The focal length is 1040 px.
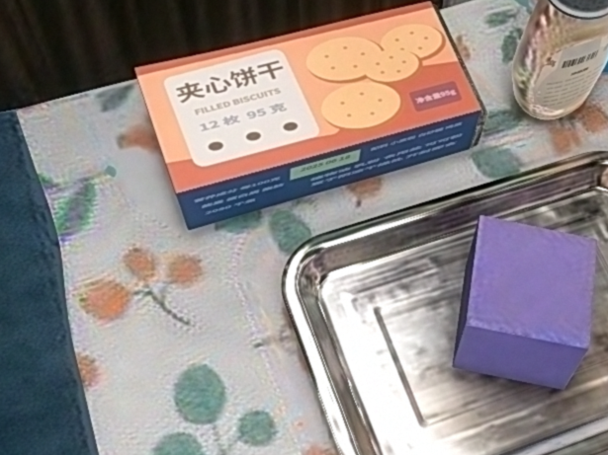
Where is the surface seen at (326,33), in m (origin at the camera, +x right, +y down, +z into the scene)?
(0.015, -0.128, 0.687)

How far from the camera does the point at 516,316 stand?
56.6cm

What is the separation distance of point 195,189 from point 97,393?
0.132m

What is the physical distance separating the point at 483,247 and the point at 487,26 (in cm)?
22.8

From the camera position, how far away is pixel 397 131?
0.654 meters

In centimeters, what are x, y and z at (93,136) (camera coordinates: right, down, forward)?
(-13.8, -6.0, 70.9)

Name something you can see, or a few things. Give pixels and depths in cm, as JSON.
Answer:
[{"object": "beige bottle", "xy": [549, 39], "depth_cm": 63.1}, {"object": "purple cube", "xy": [509, 291], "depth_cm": 57.3}]

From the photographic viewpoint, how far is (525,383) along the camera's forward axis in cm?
62.0

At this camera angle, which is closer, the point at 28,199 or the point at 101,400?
the point at 101,400

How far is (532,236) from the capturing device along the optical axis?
0.588m

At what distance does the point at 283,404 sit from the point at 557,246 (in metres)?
0.186

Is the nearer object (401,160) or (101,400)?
(101,400)

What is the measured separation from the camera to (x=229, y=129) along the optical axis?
65.4 centimetres

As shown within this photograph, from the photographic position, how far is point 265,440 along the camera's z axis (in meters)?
0.611

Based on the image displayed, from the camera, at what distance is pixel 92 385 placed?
2.061ft

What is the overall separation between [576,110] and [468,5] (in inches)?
4.54

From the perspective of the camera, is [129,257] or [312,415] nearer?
[312,415]

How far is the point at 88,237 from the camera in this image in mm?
669
